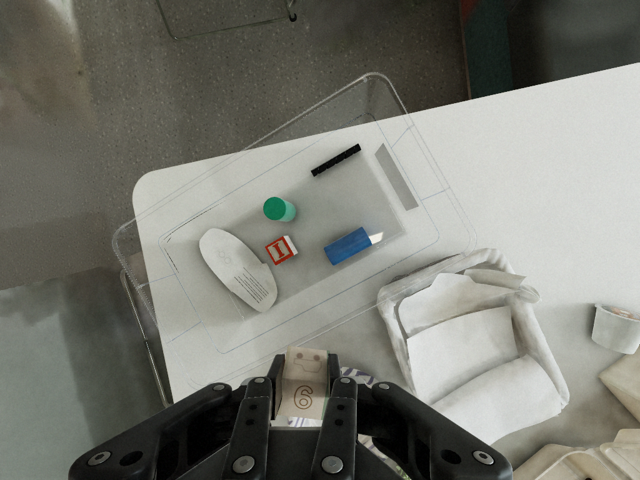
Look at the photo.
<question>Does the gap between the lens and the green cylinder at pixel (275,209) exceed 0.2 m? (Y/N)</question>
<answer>Y</answer>
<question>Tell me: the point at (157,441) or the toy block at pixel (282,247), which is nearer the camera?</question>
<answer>The point at (157,441) is the nearer one.</answer>
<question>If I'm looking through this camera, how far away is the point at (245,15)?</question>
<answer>It's 108.1 cm away.</answer>
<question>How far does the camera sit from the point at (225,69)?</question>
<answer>The camera is 110.1 cm from the point at (225,69).</answer>
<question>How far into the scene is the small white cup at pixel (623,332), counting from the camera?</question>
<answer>About 30.1 cm.</answer>
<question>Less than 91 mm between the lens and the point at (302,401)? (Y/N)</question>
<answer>N</answer>
